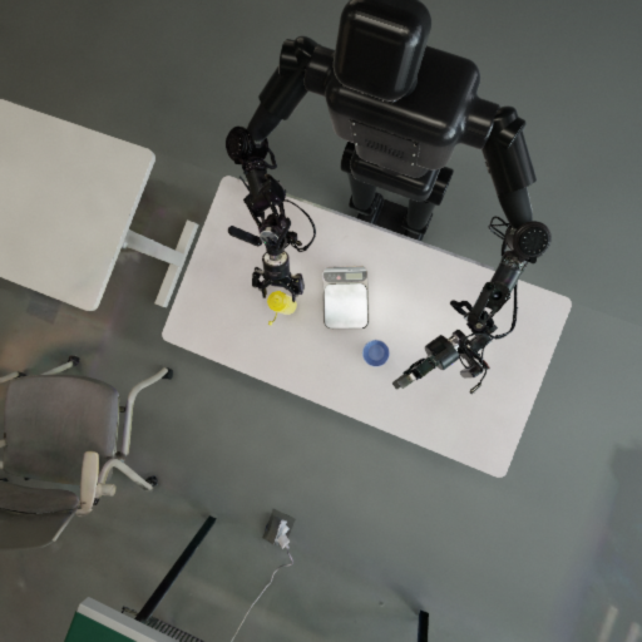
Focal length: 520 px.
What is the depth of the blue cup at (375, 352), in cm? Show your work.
Physical size ≈ 8.5 cm
Opposite edges: (366, 362), (385, 343)
Size in pixels = √((385 - 366)² + (362 - 343)²) = 27 px
Distance = focal length · physical size / size in pixels = 520 · 8.5 / 27 = 163.7 cm
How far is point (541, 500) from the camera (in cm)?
228.4
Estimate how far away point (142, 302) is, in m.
2.548
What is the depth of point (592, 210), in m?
2.314
